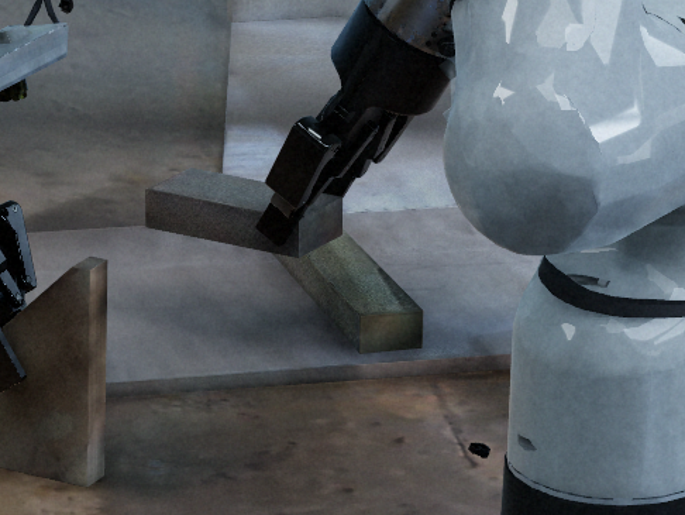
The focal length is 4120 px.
[request] Could you check which is nearer to the camera, the surface at (658, 28) or the wooden triangular gusset plate at (44, 412)?
[reply] the surface at (658, 28)
[request] Could you check which is nearer to the camera, the surface at (599, 99) or the grey block at (207, 195)?
[reply] the surface at (599, 99)
[request] Could you check which is nearer to the camera, the surface at (547, 192) or the wooden block at (362, 318)?
[reply] the surface at (547, 192)
[request] Could you check which is nearer to the camera, the surface at (436, 89) or the surface at (575, 353)?
[reply] the surface at (575, 353)
[request] What's the range from the camera to the surface at (460, 361) in feet?
[reply] 8.8 ft
